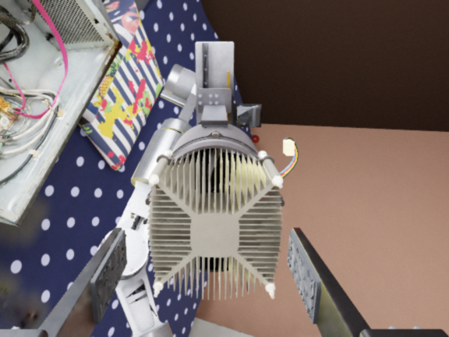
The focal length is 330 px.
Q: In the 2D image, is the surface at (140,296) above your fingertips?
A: No
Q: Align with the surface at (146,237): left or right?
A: Left
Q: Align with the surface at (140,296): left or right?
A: Left
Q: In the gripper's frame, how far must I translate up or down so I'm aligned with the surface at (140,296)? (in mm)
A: 218 mm down
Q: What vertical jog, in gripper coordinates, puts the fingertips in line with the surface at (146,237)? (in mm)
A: 122 mm down
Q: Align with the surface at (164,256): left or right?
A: Left
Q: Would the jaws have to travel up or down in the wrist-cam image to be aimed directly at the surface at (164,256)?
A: Down
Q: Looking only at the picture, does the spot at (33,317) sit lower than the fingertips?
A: Yes
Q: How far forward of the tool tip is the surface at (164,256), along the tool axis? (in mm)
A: 10 mm
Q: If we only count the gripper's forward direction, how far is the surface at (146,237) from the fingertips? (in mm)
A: 250 mm
